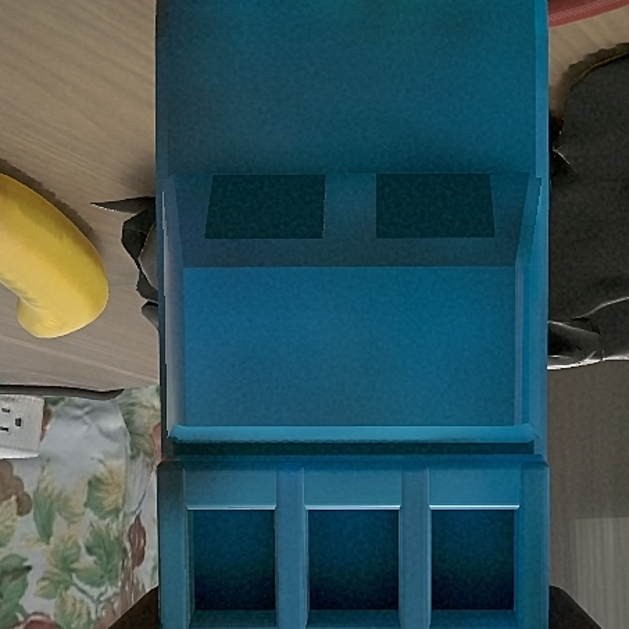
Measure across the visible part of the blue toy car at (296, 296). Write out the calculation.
True size ≈ 3.0 cm
Edge pixels: (158, 296), (548, 296)
Size in pixels = 548 − 158 = 390 px
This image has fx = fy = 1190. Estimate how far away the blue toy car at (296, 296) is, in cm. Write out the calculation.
Distance = focal length × true size ÷ size in pixels = 1190 × 3.0 ÷ 390 = 9.2 cm
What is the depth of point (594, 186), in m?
0.359
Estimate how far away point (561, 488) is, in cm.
189.9
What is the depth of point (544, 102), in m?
0.096
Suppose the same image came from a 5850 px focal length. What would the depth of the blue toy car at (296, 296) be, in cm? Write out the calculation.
Distance = focal length × true size ÷ size in pixels = 5850 × 3.0 ÷ 390 = 45.0 cm
